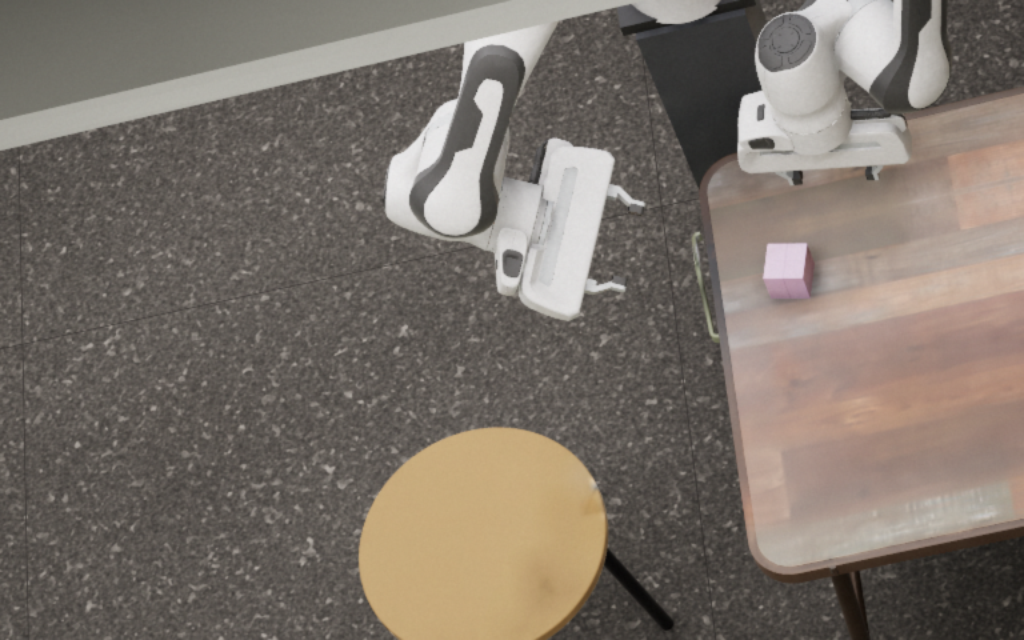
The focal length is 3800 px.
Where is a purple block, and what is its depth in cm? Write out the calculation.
Pixel: (780, 272)
Opposite edges: (788, 244), (788, 298)
Apparent size = 298 − 244 = 54 px
Physical size ≈ 6.7 cm
Distance from the camera = focal length × physical size ÷ apparent size = 3800 × 6.7 ÷ 54 = 471.5 cm
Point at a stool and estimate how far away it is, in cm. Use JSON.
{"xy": [476, 568], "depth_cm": 485.7}
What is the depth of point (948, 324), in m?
4.575
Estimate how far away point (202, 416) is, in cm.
561.8
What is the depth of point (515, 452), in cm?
492.7
